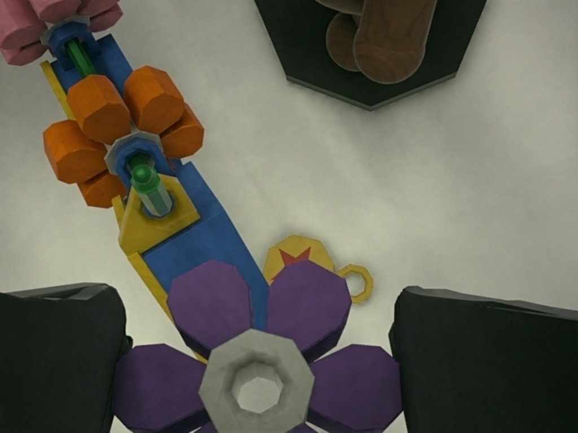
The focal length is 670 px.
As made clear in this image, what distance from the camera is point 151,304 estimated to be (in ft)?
1.212

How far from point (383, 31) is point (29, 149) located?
23.2 centimetres

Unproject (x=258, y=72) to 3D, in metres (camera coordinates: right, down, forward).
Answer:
(-0.018, -0.084, 0.390)

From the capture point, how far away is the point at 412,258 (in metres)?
0.362

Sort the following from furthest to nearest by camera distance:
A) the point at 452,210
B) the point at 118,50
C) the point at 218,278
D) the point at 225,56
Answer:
the point at 225,56 → the point at 452,210 → the point at 118,50 → the point at 218,278

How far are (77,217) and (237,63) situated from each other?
0.128 meters

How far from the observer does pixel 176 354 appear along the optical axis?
0.349ft

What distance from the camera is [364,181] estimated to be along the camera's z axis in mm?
372

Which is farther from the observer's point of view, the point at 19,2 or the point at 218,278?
the point at 19,2

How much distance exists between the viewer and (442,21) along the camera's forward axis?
0.375 metres

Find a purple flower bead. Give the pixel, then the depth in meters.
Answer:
(188, 401), 0.103 meters

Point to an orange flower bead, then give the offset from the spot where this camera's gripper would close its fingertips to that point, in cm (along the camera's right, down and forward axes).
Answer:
[90,167], offset (-5.2, -2.4, 8.0)

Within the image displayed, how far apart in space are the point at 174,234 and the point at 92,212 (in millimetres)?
233

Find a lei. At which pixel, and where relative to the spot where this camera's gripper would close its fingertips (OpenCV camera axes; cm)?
(152,200), offset (-2.1, -1.3, 1.5)

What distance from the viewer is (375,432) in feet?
0.340

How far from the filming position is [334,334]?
0.110 metres

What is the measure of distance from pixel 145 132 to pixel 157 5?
0.778 ft

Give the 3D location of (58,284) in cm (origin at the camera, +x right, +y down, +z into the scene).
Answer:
(-12.9, 3.8, 37.6)

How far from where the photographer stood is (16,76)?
1.323 feet

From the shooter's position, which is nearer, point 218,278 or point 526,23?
point 218,278
